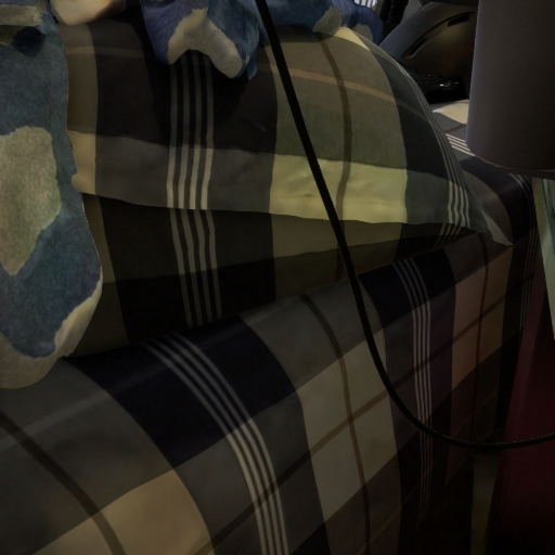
Q1. Say the depth of the spot at pixel (498, 412). Use millimetres. Number only.
A1. 1124

Q2. distance from the spot at pixel (398, 125) to the spot at pixel (498, 412) in millimetres? Number only.
A2. 580

Q3. Report the depth value at the spot at pixel (398, 125). Use millimetres. Number only.
A3. 720

Q4. For this image, determine the depth of the spot at pixel (366, 439). Use millimetres. Number only.
A4. 809

